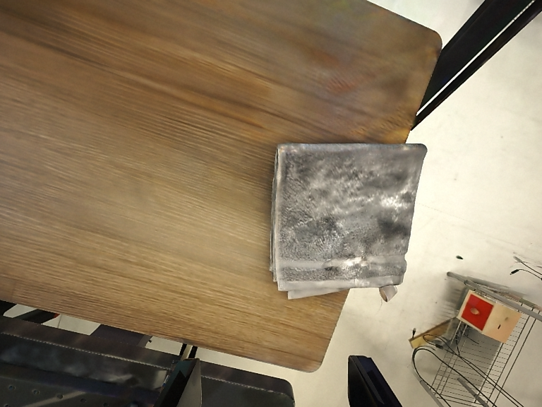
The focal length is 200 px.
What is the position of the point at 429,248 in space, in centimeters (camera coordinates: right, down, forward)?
(82.2, 23.3, 103.6)

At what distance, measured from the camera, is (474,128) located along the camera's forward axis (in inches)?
38.50

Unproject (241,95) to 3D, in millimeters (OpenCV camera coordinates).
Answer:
(-33, -121, 222)

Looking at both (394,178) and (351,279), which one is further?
(351,279)

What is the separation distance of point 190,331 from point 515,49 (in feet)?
5.55

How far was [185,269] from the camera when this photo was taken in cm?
24.0

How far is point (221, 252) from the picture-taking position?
241 millimetres

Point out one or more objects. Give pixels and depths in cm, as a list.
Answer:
- grey towel (317,213): 21.7 cm
- box (480,311): 85.4 cm

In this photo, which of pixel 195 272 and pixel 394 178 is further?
pixel 195 272

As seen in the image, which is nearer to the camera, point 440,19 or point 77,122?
point 77,122

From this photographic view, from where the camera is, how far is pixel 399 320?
42.27 inches

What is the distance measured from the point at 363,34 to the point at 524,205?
4.877 feet

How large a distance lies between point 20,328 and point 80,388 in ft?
0.34

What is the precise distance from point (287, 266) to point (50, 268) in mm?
273

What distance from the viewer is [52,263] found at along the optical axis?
22.9 centimetres

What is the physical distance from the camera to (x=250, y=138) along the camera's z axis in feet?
0.75

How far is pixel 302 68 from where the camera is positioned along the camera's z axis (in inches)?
8.80

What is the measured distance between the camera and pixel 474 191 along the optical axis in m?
1.02
